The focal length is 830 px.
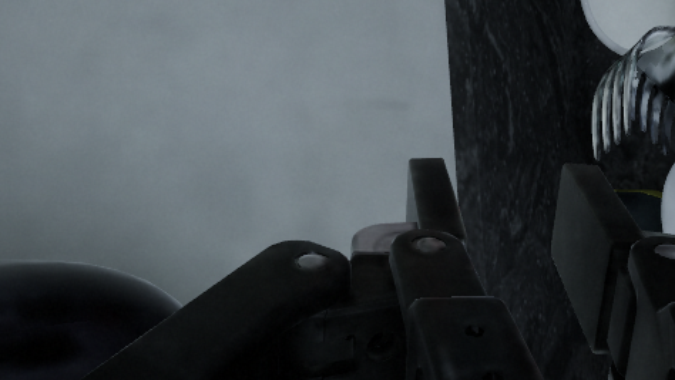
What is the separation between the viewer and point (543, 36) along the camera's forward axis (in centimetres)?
46.2

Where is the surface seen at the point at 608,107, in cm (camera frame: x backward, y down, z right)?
(-29.5, -3.0, 9.7)

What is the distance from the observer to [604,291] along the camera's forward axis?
13.9 centimetres

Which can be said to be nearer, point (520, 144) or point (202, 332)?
point (202, 332)

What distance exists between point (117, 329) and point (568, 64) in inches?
13.79

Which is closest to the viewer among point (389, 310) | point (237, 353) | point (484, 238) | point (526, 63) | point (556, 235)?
point (237, 353)

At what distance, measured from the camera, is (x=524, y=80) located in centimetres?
45.0

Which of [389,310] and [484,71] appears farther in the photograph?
[484,71]

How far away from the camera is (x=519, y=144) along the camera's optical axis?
0.444m

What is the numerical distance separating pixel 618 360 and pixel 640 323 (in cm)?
1.6

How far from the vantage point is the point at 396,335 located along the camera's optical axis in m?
0.125

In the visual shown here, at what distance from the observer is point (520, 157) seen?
1.458ft

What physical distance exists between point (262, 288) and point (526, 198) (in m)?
0.351

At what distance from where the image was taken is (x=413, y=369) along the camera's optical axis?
10.5 centimetres

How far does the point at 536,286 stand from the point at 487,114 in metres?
0.098

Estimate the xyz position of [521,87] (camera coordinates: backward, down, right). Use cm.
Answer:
(-44.8, -5.6, 10.0)

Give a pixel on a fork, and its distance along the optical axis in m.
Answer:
[665, 66], 0.331 m

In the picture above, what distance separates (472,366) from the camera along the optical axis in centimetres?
9.2
